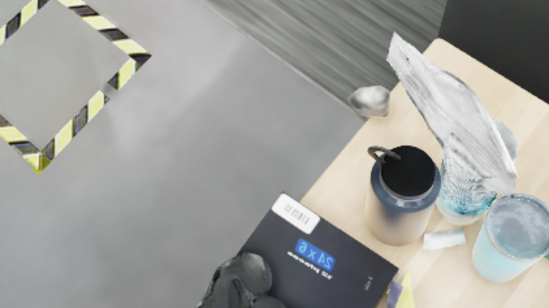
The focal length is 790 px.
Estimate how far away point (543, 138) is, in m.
1.162
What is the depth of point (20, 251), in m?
2.257
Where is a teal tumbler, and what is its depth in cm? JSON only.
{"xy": [517, 242], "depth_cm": 95.1}
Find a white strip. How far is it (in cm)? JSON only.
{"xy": [440, 242], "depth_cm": 111.1}
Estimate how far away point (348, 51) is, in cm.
242.6
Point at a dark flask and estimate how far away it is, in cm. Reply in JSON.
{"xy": [414, 185], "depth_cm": 95.7}
